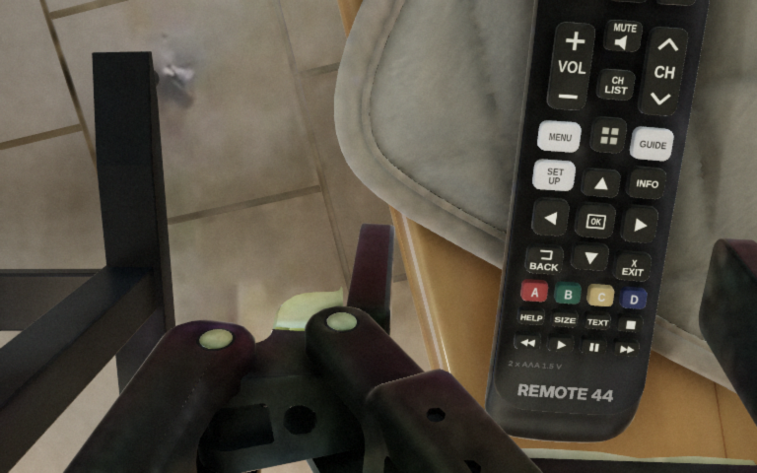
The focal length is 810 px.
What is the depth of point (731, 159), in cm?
22.8
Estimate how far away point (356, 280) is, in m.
0.140
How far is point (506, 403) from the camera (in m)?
0.226
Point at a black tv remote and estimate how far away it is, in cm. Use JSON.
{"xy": [611, 259], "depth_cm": 21.4}
